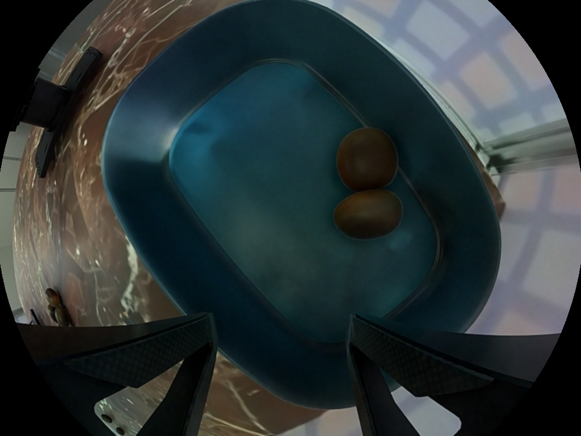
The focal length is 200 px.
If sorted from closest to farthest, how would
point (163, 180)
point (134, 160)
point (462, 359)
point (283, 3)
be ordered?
point (462, 359)
point (283, 3)
point (134, 160)
point (163, 180)

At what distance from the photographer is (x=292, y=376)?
101 mm

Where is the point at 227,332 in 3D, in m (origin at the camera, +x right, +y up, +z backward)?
(-0.034, -0.061, -0.093)

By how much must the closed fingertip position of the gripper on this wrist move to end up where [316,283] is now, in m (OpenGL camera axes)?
(0.021, -0.002, -0.066)

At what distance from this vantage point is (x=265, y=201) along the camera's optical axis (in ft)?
0.422

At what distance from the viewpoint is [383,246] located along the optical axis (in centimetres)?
12.8

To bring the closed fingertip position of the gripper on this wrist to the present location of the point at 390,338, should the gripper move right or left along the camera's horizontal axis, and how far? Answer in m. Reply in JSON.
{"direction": "right", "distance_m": 0.023}

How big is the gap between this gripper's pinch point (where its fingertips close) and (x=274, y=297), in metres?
0.069

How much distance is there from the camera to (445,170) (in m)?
0.091

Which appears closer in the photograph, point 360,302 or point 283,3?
point 283,3

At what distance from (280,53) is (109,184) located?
14.5 centimetres

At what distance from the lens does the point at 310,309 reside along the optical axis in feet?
0.434

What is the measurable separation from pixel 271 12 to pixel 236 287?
0.181 meters

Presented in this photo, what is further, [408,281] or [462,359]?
[408,281]

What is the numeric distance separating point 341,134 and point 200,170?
9.9cm

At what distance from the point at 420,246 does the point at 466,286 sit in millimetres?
47

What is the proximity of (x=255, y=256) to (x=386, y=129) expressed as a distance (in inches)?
4.74

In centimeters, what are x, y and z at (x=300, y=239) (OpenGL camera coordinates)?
(0.6, -1.4, -12.9)

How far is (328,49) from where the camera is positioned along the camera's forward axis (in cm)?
9.5

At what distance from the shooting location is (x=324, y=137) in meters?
0.125

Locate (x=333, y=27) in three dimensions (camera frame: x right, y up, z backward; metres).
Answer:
(0.024, 0.108, -0.077)

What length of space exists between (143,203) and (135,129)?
0.051 m

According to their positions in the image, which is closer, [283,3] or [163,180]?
[283,3]

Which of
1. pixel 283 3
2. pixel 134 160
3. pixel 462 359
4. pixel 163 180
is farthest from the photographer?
pixel 163 180

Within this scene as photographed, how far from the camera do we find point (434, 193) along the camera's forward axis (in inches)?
4.37

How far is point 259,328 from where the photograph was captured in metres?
0.114

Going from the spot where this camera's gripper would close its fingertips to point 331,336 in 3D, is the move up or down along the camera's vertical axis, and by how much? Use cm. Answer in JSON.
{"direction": "down", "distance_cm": 4.7}
